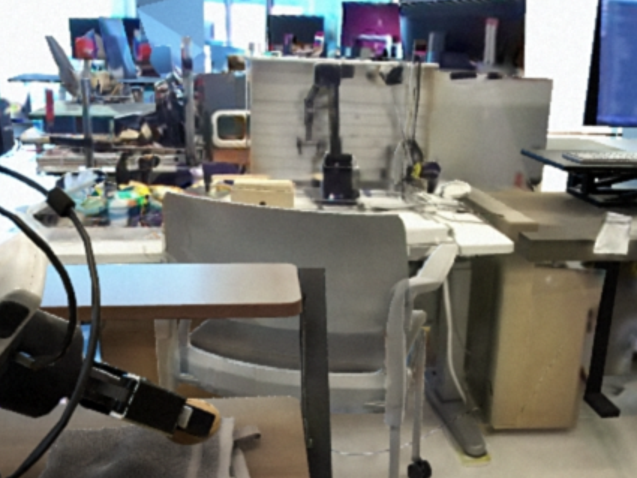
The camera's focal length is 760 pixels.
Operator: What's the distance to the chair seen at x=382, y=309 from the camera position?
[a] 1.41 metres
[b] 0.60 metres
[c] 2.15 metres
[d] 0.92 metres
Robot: [a]
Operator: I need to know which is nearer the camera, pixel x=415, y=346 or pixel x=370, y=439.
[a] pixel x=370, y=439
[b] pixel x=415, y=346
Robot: [b]
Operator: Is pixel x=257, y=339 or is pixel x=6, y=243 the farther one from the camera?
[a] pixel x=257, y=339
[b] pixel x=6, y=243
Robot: [a]
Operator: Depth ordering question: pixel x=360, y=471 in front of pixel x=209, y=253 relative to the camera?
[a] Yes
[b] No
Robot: [b]
